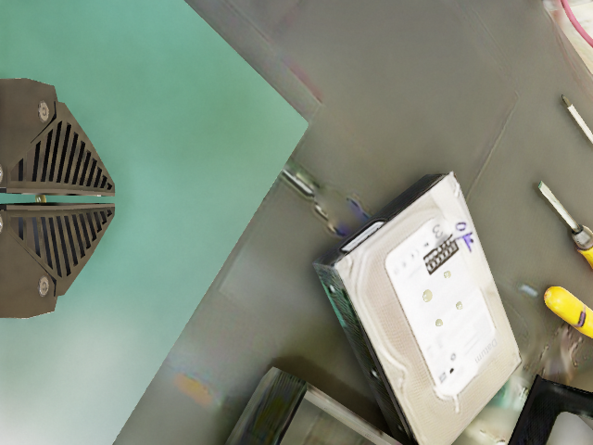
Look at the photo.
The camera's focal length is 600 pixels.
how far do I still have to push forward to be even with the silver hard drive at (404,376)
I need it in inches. Approximately 4.9 in
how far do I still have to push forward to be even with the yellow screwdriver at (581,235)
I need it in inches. Approximately 10.0 in
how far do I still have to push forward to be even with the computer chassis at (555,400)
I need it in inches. Approximately 9.1 in
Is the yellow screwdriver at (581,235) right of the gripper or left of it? Right
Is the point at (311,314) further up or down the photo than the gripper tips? Down
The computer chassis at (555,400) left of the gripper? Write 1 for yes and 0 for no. 0
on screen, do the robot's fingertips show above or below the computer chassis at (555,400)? Above
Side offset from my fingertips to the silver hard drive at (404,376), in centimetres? 12.5 cm right
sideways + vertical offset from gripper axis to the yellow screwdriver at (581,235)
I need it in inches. 10.4 in right, 1.0 in down
